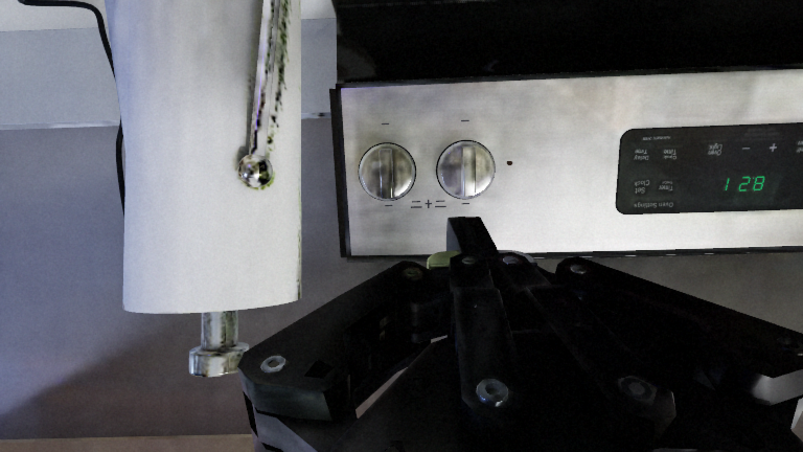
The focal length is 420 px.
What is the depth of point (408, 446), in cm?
7.1
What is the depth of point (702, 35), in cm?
41.0
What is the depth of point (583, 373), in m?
0.079
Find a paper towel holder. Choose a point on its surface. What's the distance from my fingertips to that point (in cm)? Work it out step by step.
Where the fingertips would meet: pixel (462, 238), depth ≈ 17.3 cm
Paper towel holder: pixel (258, 165), depth ≈ 22.8 cm
Forward = object depth - fingertip depth = 22.8 - 17.3 = 5.5 cm
Right of the fingertips ≈ -10.3 cm
Down from the fingertips ≈ -3.8 cm
Total distance = √(forward² + right² + down²) = √(5.5² + (-10.3)² + (-3.8)²) = 12.3 cm
